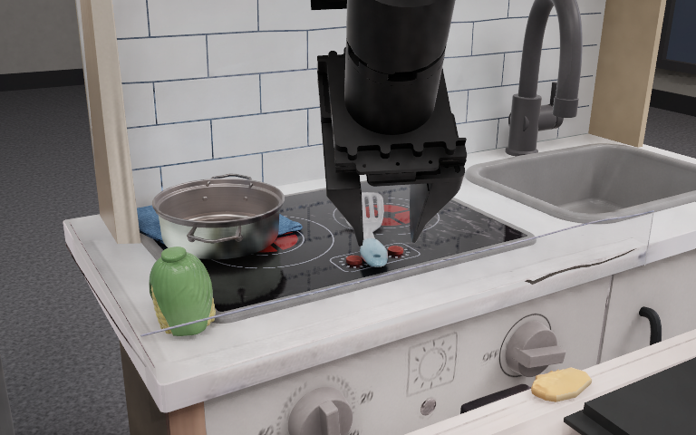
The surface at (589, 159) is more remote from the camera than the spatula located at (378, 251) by 32.0 cm.
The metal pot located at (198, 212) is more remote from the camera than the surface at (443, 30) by 21.7 cm.
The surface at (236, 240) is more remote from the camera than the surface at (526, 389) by 13.0 cm.
